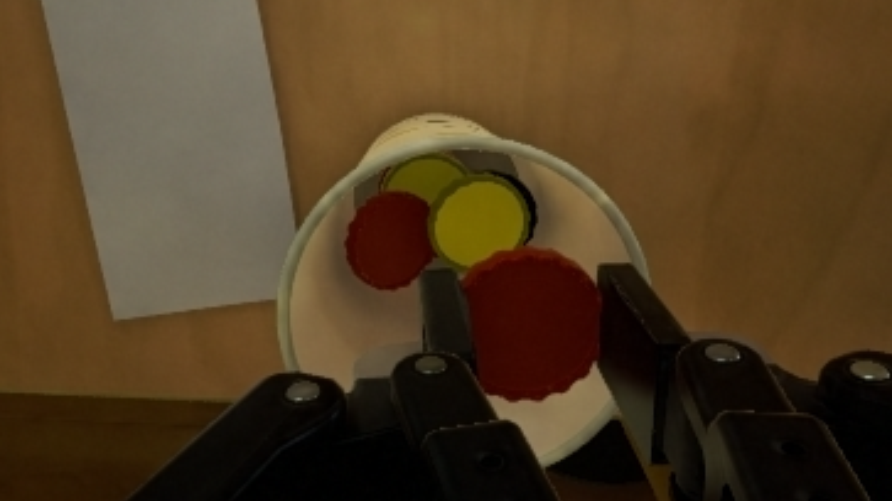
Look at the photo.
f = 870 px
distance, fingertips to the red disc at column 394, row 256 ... 0.10 meters
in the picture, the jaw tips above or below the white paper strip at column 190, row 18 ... Below
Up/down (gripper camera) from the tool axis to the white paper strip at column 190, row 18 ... Up
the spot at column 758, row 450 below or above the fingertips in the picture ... Below
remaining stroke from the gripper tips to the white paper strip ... 0.14 meters
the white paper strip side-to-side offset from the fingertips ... 0.09 meters left
